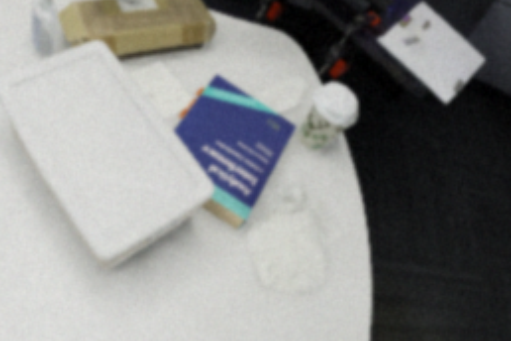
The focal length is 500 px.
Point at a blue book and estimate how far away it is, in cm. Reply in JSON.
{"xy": [236, 135], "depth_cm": 88.0}
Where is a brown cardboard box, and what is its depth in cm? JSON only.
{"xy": [127, 32], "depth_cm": 88.1}
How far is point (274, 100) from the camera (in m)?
1.013
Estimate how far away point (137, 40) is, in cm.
89.8
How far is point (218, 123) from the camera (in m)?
0.878
